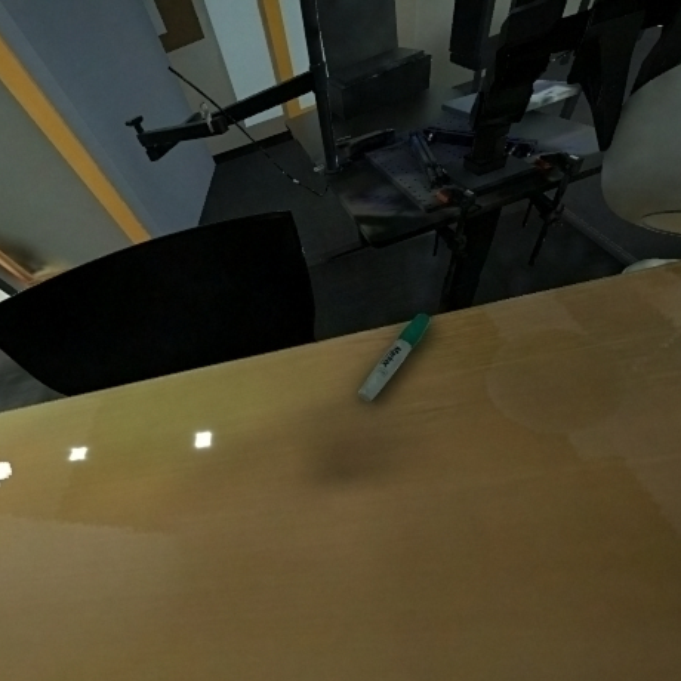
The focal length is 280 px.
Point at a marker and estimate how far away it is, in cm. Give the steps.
Position in the image: (397, 357)
Edge pixels: (362, 399), (405, 342)
Apparent size = √((405 - 362)² + (399 - 342)²) = 71 px
Physical size ≈ 8.6 cm
Depth = focal length · physical size / apparent size = 280 · 8.6 / 71 = 33.9 cm
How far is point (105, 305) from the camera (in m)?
0.420
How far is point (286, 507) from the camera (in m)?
0.272
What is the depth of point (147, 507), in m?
0.305
